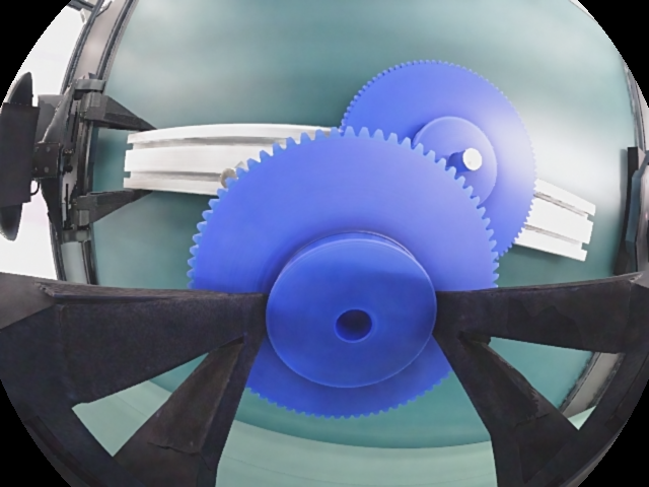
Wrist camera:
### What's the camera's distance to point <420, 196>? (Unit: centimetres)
Approximately 7.3 centimetres.

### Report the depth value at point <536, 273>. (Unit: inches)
Approximately 7.4 inches.

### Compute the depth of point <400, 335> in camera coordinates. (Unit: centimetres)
Approximately 7.3 centimetres.

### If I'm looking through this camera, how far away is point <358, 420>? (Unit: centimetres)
Approximately 25.4 centimetres.

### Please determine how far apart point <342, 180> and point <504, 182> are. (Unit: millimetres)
Approximately 135 millimetres.

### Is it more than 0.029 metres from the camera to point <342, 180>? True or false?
True.

